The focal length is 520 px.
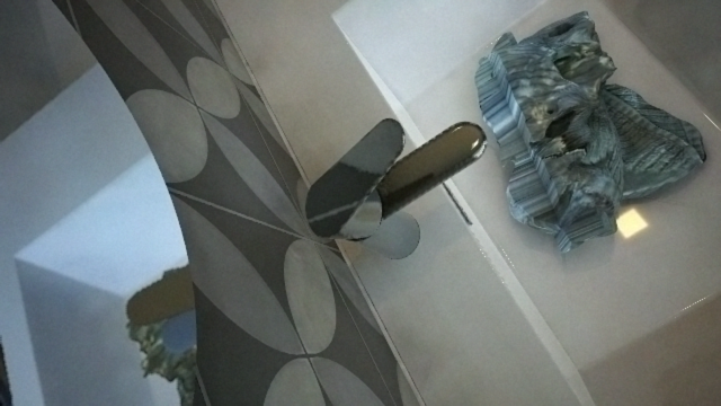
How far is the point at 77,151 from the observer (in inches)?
9.23

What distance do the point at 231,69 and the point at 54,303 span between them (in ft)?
1.468

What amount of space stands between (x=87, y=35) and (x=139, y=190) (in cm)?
14.0

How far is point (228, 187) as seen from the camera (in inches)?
15.10

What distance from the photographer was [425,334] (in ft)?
1.595

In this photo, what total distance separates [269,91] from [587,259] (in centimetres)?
41.3

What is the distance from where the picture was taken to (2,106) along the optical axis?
210 mm

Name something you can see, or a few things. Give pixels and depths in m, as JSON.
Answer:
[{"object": "chrome tap handle", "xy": [345, 211], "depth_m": 0.373}, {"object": "blue-green towel", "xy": [532, 98], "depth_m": 0.533}]

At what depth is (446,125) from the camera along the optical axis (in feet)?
2.179

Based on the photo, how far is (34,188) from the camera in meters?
0.198

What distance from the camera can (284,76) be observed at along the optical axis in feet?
2.037

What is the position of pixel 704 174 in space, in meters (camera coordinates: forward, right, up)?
(0.538, 0.359, 0.030)

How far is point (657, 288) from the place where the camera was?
0.531 metres

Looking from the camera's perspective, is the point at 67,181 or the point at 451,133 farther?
the point at 451,133

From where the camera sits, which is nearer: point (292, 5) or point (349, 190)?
point (349, 190)

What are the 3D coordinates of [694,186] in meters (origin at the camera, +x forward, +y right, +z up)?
(0.539, 0.349, 0.017)

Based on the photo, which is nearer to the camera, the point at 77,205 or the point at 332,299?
the point at 77,205

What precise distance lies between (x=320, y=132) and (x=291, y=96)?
6.5 cm
